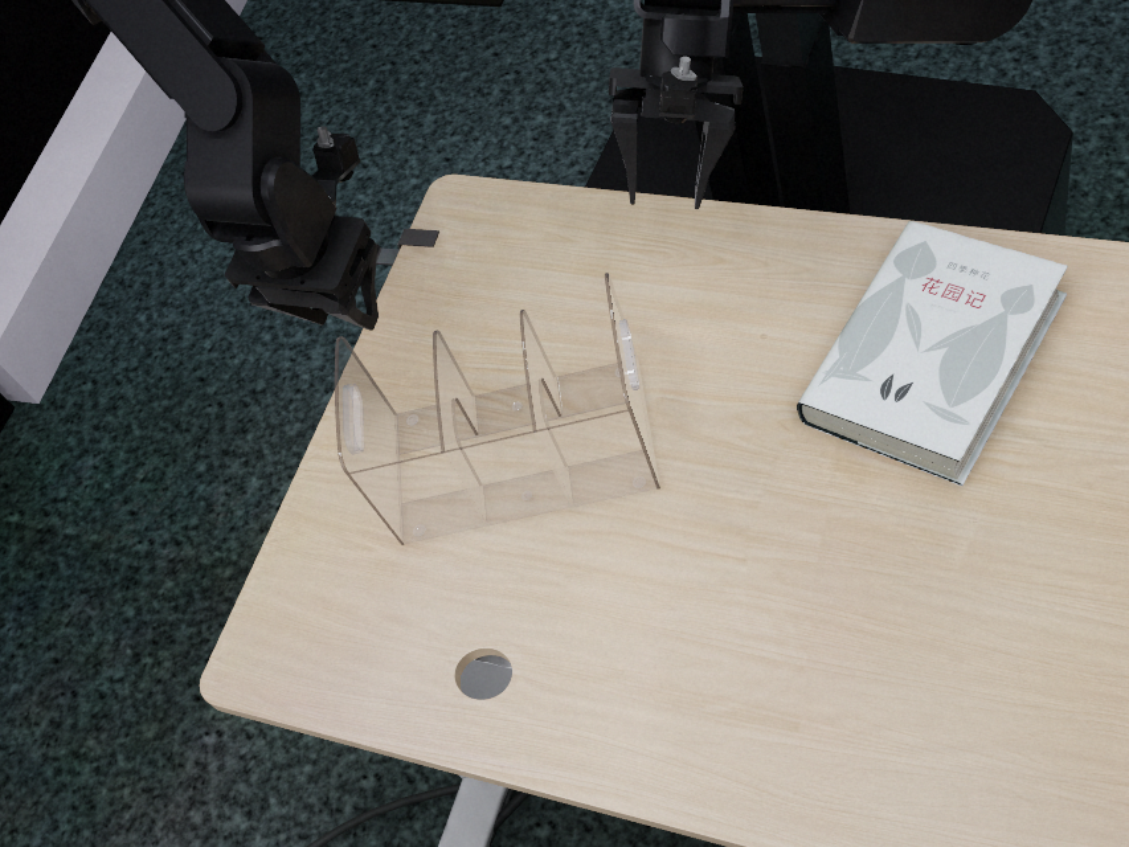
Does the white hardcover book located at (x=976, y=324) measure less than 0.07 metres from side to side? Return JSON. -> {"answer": false}
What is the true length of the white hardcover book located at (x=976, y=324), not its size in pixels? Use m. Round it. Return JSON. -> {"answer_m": 0.2}
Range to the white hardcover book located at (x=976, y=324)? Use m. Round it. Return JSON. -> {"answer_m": 1.2}
